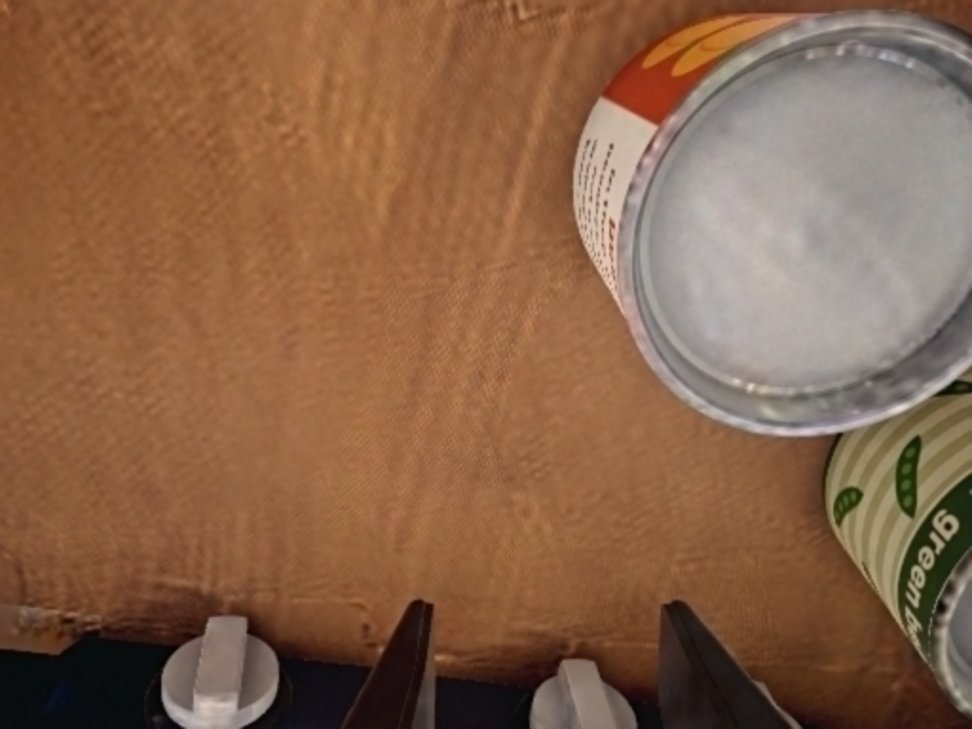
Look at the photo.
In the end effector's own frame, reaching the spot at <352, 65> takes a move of 34mm left, 79mm up and 83mm forward.
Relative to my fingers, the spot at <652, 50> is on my right.
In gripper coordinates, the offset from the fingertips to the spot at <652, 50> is 25mm right, 81mm up and 76mm forward.
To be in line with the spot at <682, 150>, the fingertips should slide 23mm right.
